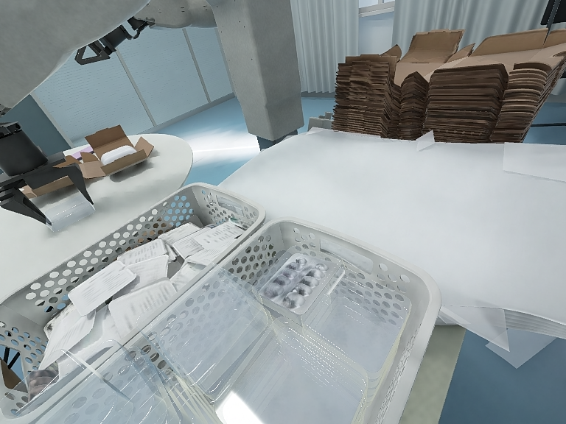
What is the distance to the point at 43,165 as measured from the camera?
0.405 m

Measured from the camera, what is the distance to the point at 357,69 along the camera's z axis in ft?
1.344

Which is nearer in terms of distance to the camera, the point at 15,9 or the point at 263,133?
the point at 15,9

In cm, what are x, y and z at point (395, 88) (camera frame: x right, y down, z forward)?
(18.7, -20.5, 41.0)

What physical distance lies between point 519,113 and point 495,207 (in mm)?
130

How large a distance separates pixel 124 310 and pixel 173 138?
608 millimetres

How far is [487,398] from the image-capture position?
2.513 ft

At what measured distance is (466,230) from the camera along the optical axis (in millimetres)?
315

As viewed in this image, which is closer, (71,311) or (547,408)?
(71,311)

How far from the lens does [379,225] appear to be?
1.146ft

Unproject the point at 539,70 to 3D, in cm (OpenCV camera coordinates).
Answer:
(30.2, -16.7, 29.1)

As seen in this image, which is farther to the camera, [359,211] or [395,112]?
[395,112]

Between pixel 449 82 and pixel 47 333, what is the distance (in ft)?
2.065

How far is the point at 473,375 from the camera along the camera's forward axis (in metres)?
0.816

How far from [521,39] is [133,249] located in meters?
0.699

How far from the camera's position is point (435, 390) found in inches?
9.01

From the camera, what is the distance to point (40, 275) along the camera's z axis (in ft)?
0.997
